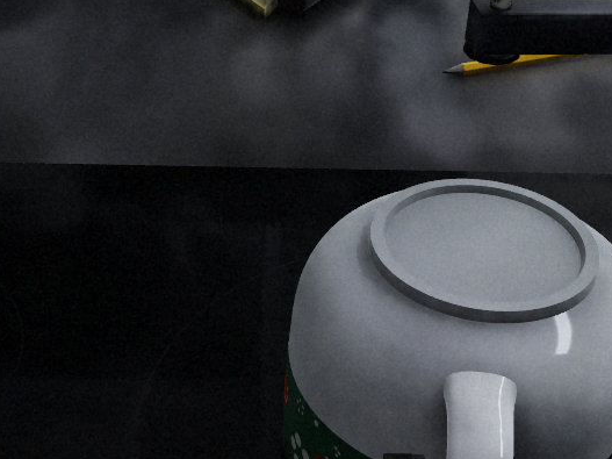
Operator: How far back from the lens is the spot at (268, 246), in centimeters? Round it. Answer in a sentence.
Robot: That's 44 cm.
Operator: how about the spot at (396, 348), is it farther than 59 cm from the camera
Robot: no
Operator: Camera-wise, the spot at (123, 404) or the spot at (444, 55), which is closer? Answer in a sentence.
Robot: Pretty sure it's the spot at (123, 404).
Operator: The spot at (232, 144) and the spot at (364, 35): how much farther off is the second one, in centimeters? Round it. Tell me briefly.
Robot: 13 cm, approximately.
